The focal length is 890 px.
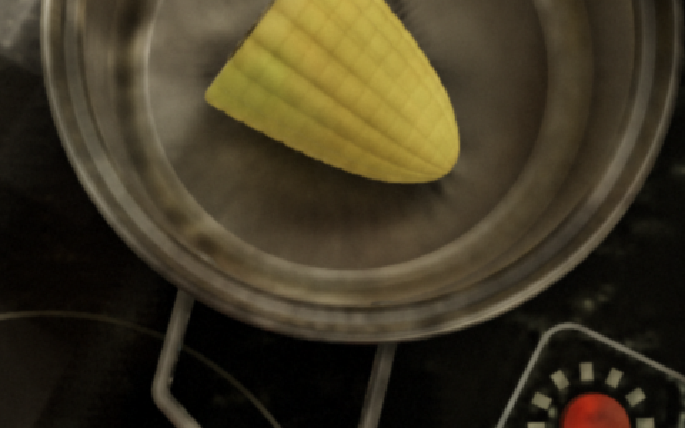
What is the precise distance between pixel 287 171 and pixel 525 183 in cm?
4.3

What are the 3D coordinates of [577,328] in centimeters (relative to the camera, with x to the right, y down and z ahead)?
(4.2, 2.1, 16.5)

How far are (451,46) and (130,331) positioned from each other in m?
0.079

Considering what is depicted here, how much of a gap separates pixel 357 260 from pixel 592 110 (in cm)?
4.9

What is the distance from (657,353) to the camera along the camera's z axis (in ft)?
0.544

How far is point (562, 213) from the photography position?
14.5 centimetres

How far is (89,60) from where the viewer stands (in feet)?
0.469

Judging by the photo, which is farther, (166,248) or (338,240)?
(338,240)

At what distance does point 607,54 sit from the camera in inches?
6.16

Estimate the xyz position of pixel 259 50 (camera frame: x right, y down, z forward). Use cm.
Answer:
(-1.3, -2.5, 13.4)

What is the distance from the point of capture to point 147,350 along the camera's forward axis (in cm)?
16.0

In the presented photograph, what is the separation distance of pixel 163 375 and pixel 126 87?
0.187 feet

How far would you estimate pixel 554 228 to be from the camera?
141 mm

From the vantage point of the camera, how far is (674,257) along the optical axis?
0.551 feet

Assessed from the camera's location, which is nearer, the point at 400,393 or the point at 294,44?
the point at 294,44

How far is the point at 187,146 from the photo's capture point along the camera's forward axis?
0.163 meters

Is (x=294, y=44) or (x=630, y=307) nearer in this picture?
(x=294, y=44)

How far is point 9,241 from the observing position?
16.0 cm

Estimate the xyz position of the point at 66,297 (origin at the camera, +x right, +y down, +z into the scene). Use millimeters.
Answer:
(-51, 15, 160)

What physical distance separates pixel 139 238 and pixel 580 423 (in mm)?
85

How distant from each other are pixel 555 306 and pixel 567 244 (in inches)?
1.16
